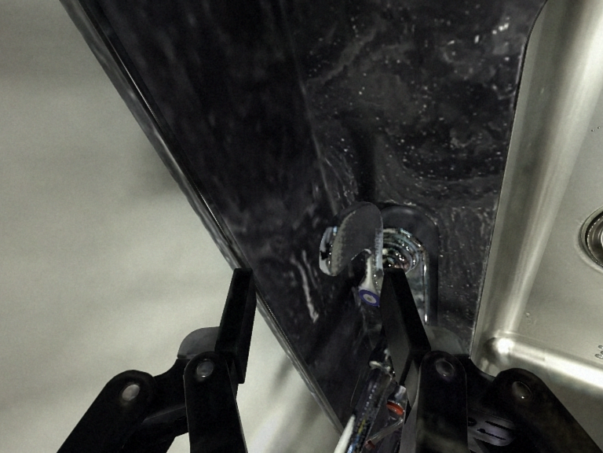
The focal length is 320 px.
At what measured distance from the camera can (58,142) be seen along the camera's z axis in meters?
0.121

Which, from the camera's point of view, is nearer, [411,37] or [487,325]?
[411,37]

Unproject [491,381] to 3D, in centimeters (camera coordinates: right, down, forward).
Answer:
(5.4, 4.4, 9.2)

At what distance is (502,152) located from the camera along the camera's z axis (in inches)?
6.57

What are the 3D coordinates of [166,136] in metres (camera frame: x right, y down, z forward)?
(-0.057, -0.038, 0.136)

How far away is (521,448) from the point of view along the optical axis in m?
0.093

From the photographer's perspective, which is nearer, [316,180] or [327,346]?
[316,180]

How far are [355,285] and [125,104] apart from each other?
266mm

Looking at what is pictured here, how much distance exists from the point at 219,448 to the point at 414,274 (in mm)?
196

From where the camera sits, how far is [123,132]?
138mm

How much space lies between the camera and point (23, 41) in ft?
0.352

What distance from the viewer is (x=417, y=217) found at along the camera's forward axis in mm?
223

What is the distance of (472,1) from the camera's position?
0.433ft

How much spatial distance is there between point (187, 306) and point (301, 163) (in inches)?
4.49

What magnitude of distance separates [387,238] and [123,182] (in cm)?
16.2

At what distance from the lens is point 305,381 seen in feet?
1.048

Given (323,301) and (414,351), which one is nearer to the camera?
(414,351)
